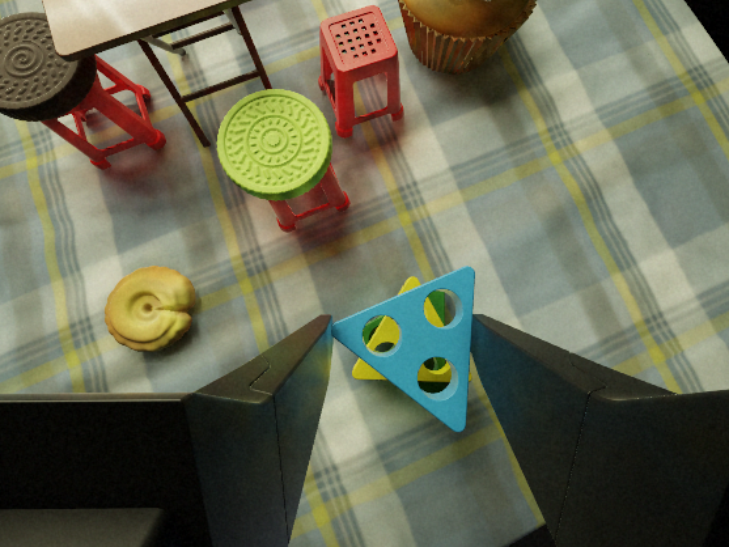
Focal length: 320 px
The light green disc located at 254,140 or the red stool located at 109,106: which one is nearer the camera? -> light green disc
How far is the blue triangle located at 406,369 from the light green disc located at 254,140 in millimetres? -> 100
Report the depth value at point 202,312. I need it in millimetres. -> 162
need distance point 653,207 to point 223,309
I need it in millimetres. -> 231
Give me the depth of the blue triangle located at 406,369. I need it in millimetres. -> 102
